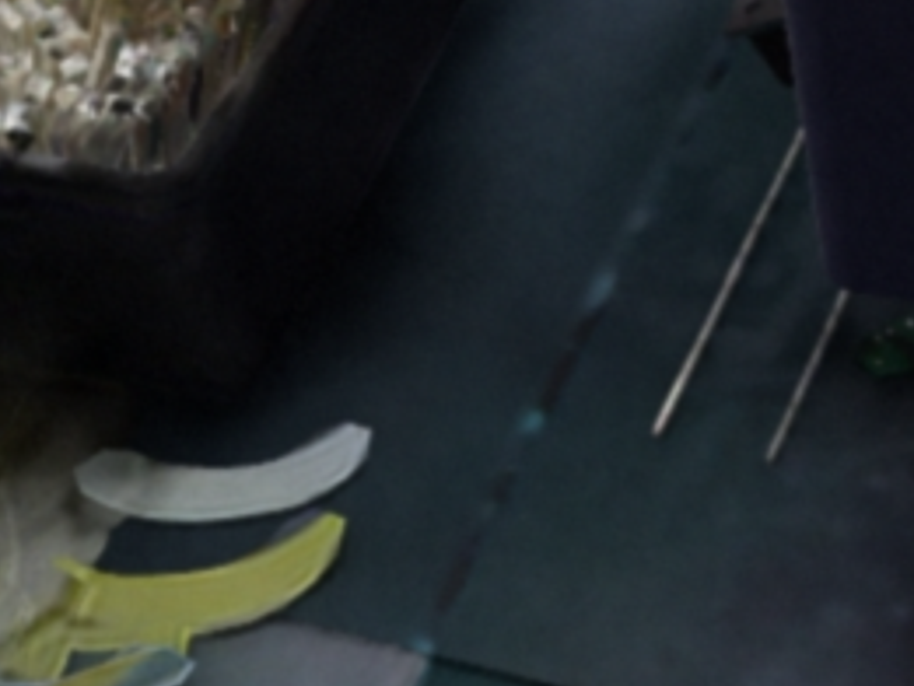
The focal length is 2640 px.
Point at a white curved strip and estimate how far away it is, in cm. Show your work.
Pixel: (134, 484)
Opposite edges: (87, 495), (367, 458)
Size in pixels = √((367 - 87)² + (495 - 458)²) = 282 px
Real size ≈ 6.2 cm
Distance = focal length · real size / size in pixels = 2640 · 6.2 / 282 = 58.0 cm
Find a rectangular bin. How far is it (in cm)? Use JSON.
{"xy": [159, 239], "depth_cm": 54.6}
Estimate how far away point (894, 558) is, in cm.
53.5
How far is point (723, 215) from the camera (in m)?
0.60
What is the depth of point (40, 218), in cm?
55.5
